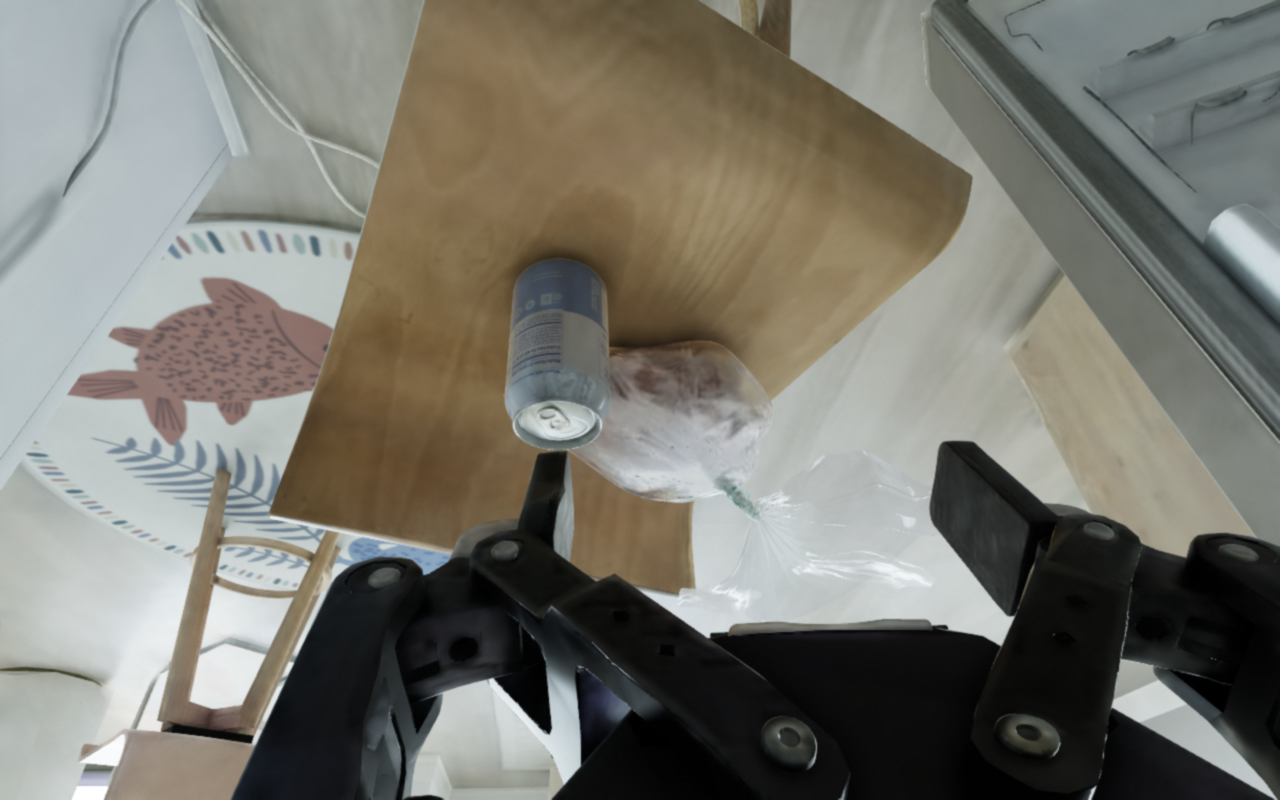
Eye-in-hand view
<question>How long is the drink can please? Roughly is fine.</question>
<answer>about 5 inches</answer>
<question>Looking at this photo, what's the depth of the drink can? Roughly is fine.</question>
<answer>about 15 inches</answer>
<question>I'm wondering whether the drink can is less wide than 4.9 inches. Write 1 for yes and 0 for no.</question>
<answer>1</answer>
